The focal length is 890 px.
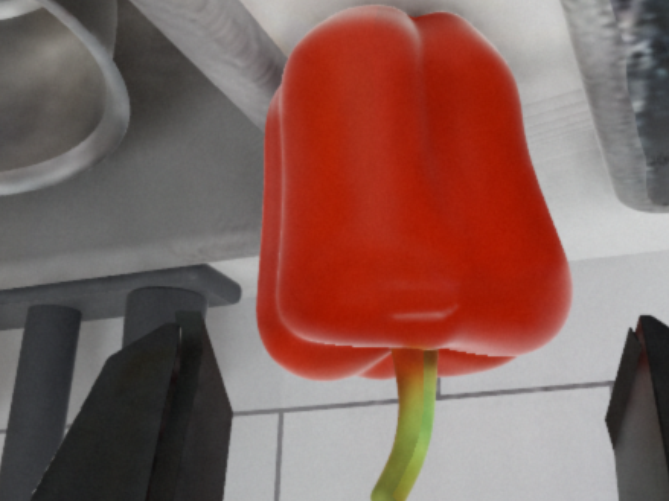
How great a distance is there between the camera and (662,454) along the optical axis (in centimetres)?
9.7

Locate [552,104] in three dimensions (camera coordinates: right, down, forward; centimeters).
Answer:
(4.3, -2.9, 17.1)

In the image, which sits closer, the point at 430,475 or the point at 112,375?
the point at 112,375

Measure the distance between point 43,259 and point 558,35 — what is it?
16.0cm

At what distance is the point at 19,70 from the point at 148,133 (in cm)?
3.6

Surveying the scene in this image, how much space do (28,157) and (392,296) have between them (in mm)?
142

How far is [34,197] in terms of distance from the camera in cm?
25.7

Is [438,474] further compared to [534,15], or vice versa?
[438,474]

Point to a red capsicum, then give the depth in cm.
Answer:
(413, 224), 11.5 cm

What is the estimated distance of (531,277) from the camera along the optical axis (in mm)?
120

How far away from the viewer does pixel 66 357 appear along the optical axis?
276mm

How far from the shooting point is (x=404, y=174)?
0.392 ft

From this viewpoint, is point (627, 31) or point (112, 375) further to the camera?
point (627, 31)

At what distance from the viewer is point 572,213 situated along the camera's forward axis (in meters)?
0.221

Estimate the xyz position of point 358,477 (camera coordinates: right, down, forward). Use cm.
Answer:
(0.7, 6.4, 25.5)

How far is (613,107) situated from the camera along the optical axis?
163 millimetres

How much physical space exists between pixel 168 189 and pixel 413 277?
139 mm

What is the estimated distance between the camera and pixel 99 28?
18.0 cm
